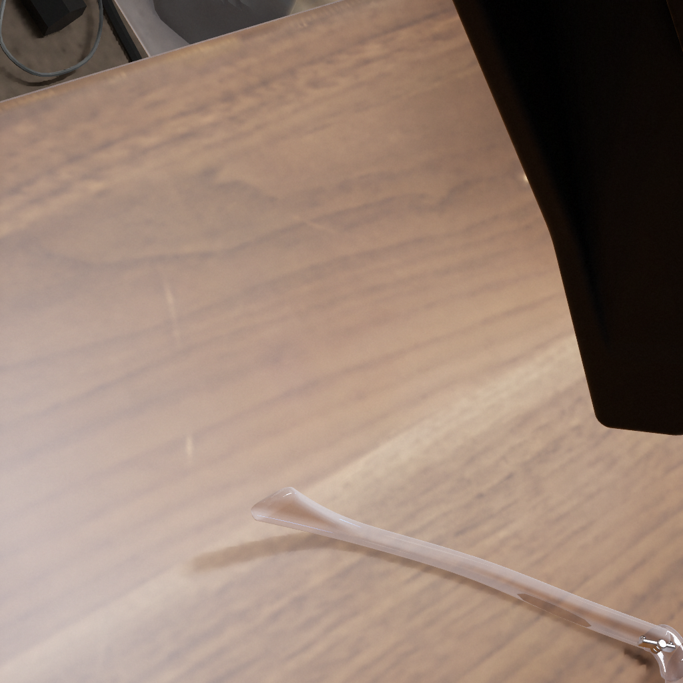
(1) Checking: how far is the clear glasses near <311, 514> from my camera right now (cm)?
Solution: 47.4cm
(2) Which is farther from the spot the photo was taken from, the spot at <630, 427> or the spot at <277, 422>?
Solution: the spot at <277, 422>
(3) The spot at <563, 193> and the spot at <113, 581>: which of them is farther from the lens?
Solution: the spot at <113, 581>
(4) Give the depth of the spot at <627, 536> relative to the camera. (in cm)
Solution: 57.3cm
